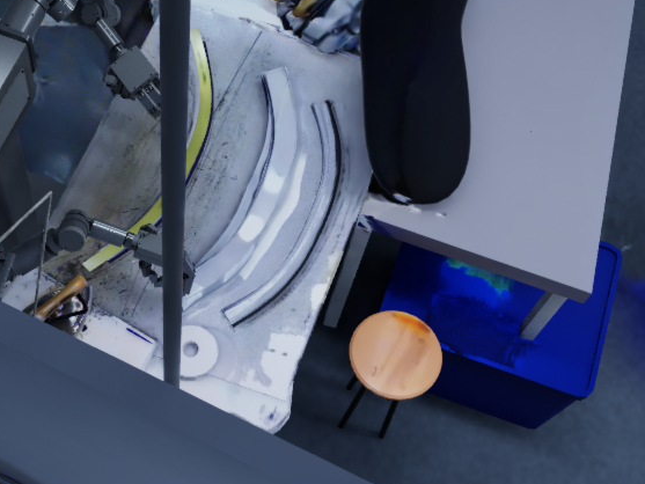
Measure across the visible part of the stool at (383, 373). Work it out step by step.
Physical size ≈ 24.2 cm
Edge pixels: (352, 367), (432, 383)
Size in the image = √((432 − 352)² + (383 − 367)²) = 82 px
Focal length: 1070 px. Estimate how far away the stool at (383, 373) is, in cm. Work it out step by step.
Distance = focal length × physical size ÷ size in the image = 1070 × 24.2 ÷ 82 = 315.8 cm
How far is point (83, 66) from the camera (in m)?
4.219
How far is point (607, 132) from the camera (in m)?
3.218
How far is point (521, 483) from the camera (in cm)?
363.3
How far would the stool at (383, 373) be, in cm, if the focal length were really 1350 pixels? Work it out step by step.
Distance = focal length × physical size ÷ size in the image = 1350 × 24.2 ÷ 82 = 398.4 cm
